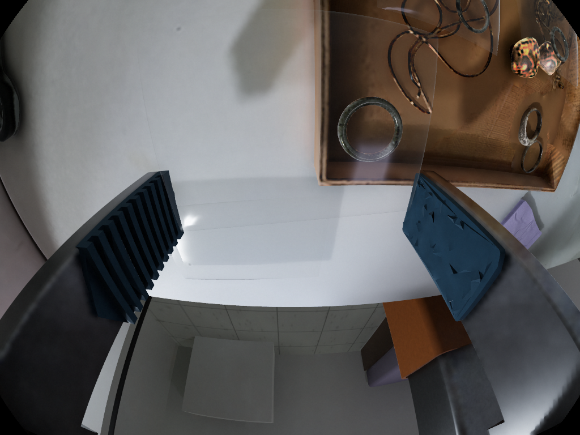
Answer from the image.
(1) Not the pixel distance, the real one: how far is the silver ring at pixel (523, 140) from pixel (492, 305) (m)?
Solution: 0.106 m
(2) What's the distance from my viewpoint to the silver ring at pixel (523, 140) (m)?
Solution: 0.074 m
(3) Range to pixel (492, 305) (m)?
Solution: 0.034 m
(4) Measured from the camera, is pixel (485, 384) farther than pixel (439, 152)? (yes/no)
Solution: yes
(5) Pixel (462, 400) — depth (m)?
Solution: 0.170 m
